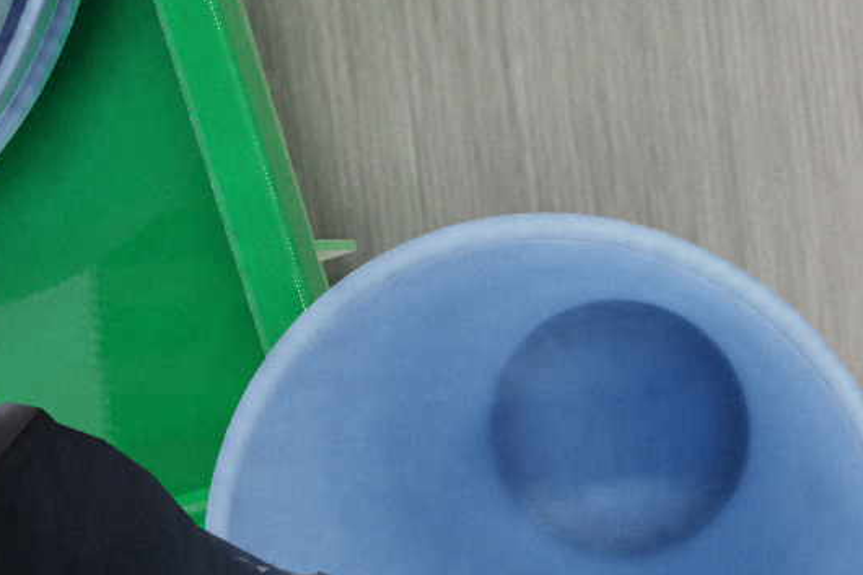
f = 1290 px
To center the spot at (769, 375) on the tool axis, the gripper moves 3.2 cm right and 4.7 cm down.
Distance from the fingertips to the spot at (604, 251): 8.3 cm.
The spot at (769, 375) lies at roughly 20.8 cm from the camera.
